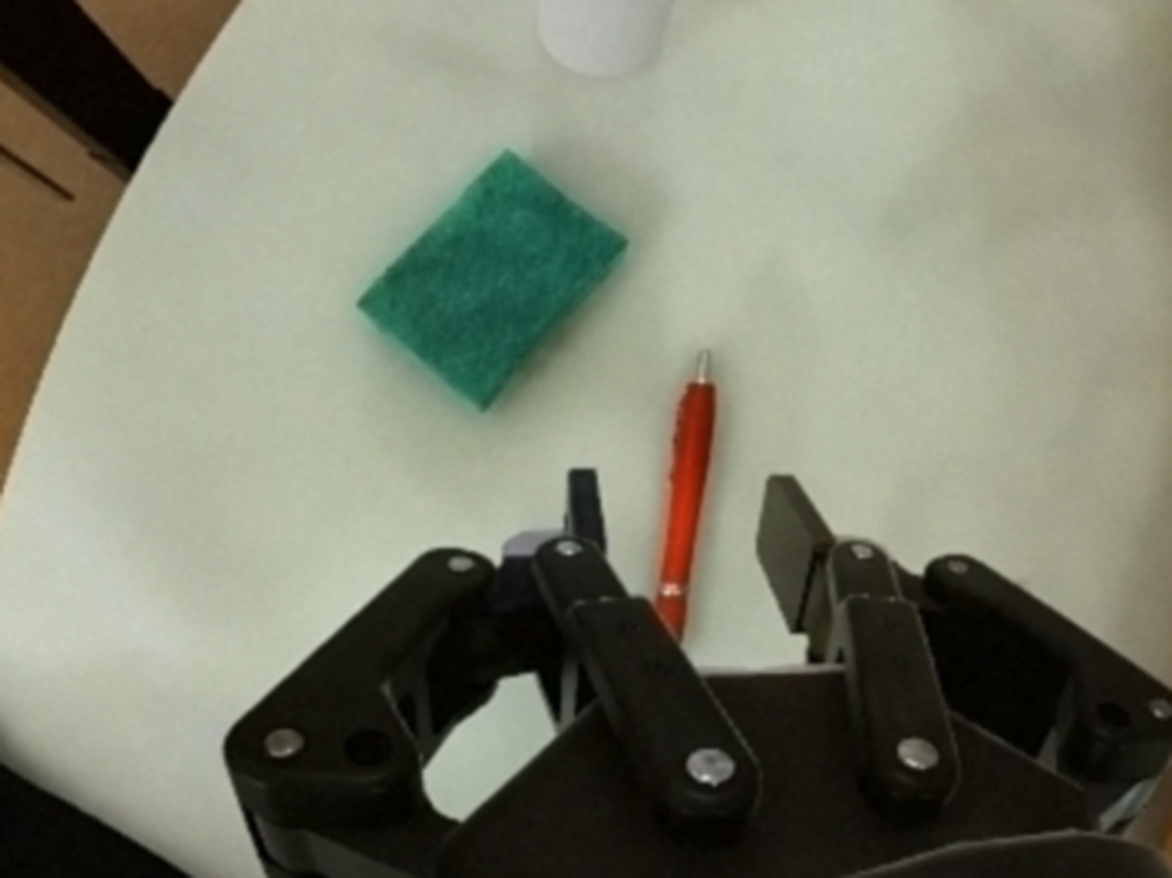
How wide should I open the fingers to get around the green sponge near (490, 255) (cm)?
5.7 cm, roughly.
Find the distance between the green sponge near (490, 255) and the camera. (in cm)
24.9 cm or so.
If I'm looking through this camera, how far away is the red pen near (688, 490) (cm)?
About 25.8 cm from the camera.
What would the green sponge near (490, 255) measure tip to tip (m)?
It measures roughly 0.081 m.
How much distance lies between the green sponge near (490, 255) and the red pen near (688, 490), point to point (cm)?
Looks like 10.8 cm.
